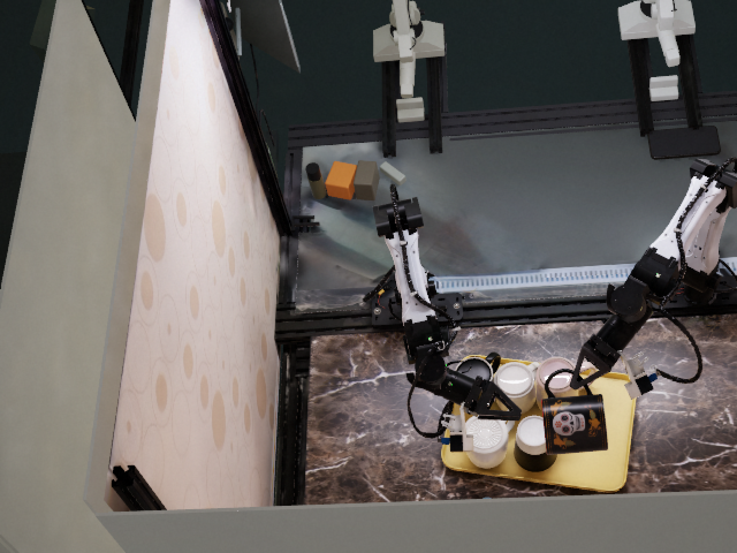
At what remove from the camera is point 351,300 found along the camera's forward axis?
9.661 feet

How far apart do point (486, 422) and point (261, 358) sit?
19.63 inches

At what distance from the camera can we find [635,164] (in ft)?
9.977

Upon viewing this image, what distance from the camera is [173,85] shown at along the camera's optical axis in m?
2.192

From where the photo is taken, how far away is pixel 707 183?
2436 millimetres

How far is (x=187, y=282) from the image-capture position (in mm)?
2182

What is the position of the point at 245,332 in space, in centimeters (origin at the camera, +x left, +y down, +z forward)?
(24.7, 11.2, 263.0)

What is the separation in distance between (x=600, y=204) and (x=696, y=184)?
55.0cm

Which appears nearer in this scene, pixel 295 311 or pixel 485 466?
pixel 485 466

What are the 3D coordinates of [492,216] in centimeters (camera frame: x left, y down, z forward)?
(-28.6, -14.0, 301.6)

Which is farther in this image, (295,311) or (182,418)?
(295,311)

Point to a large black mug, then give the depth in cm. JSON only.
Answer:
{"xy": [584, 419], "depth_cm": 237.4}

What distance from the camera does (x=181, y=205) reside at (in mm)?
2184

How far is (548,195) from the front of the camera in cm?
302.6

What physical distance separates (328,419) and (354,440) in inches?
2.98

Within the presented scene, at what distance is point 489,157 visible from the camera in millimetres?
3106

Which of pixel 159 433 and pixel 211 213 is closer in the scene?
pixel 159 433

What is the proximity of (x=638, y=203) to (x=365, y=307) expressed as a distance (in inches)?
26.28
